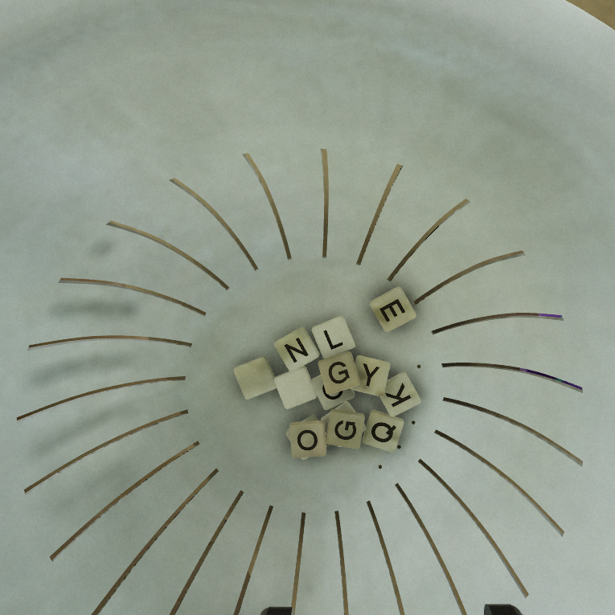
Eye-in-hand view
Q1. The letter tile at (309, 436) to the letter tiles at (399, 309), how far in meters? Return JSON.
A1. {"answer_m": 0.083}

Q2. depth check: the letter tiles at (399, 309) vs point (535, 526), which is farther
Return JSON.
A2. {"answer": "letter tiles at (399, 309)"}

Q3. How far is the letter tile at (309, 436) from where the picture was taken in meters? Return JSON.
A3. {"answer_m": 0.223}

